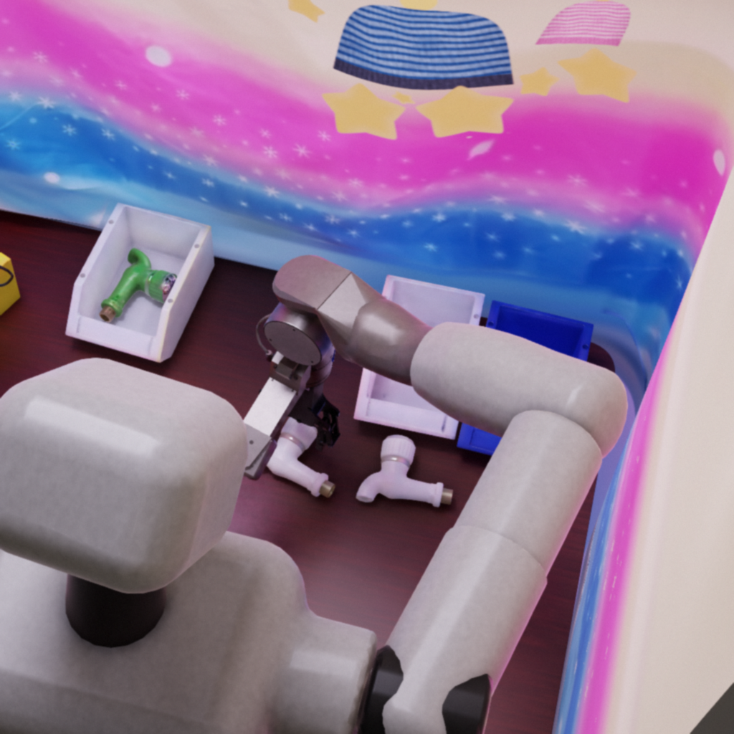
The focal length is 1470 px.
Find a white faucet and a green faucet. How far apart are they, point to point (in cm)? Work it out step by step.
White faucet: pixel (398, 487), depth: about 167.7 cm
Green faucet: pixel (130, 284), depth: about 181.2 cm
Gap across the image: about 40.5 cm
Depth gap = 181.2 - 167.7 = 13.5 cm
Straight-line distance = sqrt(gap across the image^2 + depth gap^2) = sqrt(40.5^2 + 13.5^2) = 42.7 cm
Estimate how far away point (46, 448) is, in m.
0.898
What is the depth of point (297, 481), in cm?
168.7
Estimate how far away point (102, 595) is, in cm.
101.9
